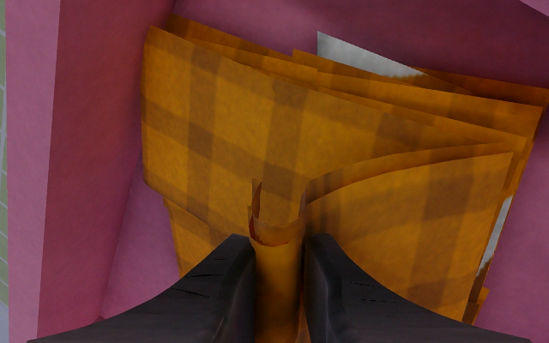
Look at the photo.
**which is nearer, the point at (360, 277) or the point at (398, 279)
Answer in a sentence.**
The nearer to the camera, of the point at (360, 277) and the point at (398, 279), is the point at (360, 277).

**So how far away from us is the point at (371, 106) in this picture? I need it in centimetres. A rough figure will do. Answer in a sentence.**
The camera is separated from the point at (371, 106) by 15 centimeters.

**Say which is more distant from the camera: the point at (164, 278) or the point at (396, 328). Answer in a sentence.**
Comparing how far the point at (164, 278) and the point at (396, 328) are from the camera, the farther is the point at (164, 278).

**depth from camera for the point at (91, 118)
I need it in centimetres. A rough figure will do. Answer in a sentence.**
The point at (91, 118) appears at a camera distance of 19 centimeters.

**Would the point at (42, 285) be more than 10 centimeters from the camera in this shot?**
yes

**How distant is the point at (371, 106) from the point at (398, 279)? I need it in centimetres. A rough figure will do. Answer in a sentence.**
The straight-line distance between the point at (398, 279) and the point at (371, 106) is 6 centimeters.

